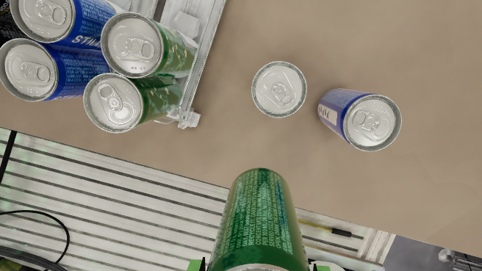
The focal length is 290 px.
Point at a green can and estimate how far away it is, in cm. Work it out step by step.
Pixel: (158, 50)
Edge pixels: (132, 77), (159, 23)
Size in the image = √((159 − 132)² + (77 − 23)²) = 60 px
Physical size ≈ 5.1 cm
Depth = focal length × physical size / size in the image = 290 × 5.1 / 60 = 24.6 cm
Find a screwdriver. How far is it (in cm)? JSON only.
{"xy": [302, 221], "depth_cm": 57.5}
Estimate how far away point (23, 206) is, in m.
0.588
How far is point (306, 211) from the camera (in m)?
0.579
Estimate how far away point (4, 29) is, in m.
0.270
